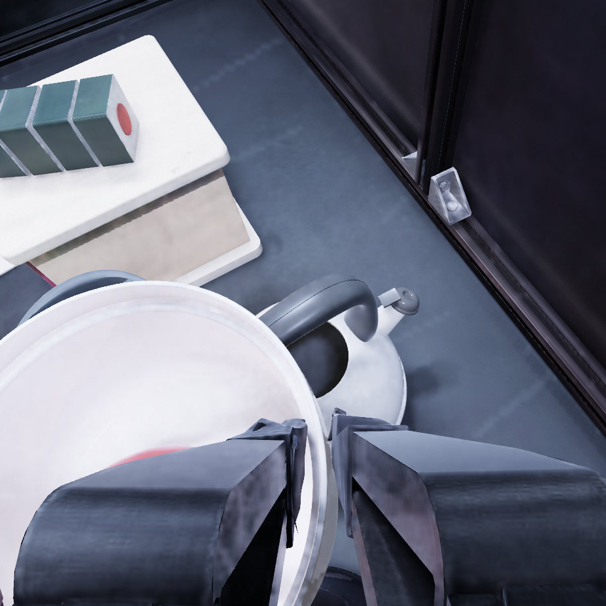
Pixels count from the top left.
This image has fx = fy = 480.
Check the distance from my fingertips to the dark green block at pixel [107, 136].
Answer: 0.240 m
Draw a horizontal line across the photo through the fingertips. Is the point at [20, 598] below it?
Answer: yes
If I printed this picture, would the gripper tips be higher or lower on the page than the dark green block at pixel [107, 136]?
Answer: lower
